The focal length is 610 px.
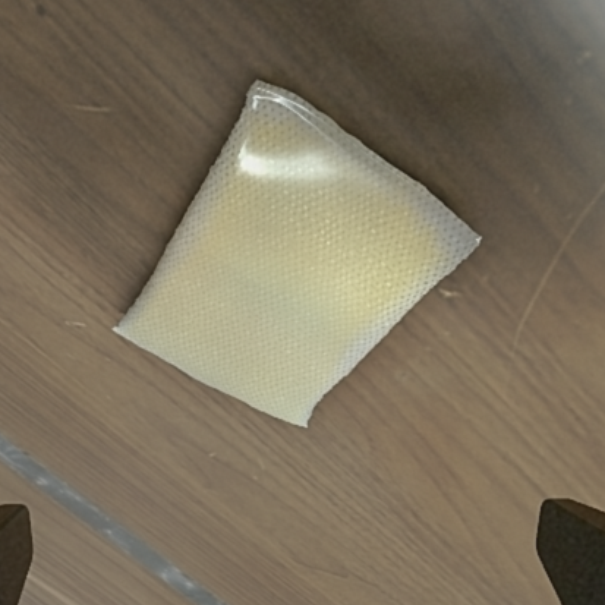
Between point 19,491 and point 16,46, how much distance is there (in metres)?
0.231

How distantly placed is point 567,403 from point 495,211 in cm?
7.7

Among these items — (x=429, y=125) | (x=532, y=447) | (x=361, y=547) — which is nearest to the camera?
(x=429, y=125)

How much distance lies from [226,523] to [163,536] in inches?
1.67

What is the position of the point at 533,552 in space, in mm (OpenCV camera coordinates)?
(98, 107, 261)

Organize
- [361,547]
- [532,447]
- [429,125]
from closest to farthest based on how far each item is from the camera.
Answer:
[429,125] → [532,447] → [361,547]

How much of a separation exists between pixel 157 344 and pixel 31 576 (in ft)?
0.805

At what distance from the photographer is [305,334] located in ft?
0.679

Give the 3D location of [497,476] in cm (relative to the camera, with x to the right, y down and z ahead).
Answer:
(7.6, 6.9, 24.2)

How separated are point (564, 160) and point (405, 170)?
0.138ft

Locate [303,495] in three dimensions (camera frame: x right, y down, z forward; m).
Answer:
(0.000, 0.088, 0.270)

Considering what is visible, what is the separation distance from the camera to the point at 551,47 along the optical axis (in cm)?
16.3

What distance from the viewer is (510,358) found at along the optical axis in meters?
0.212

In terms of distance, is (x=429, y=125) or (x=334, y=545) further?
(x=334, y=545)

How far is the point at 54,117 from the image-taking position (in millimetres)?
197

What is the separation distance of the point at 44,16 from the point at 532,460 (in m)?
0.223

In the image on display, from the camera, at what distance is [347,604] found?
0.308 meters

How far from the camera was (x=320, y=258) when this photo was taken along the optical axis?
19.1 cm

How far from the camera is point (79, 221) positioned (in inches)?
8.49

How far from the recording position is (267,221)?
7.40 inches

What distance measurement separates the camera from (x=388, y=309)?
192 millimetres
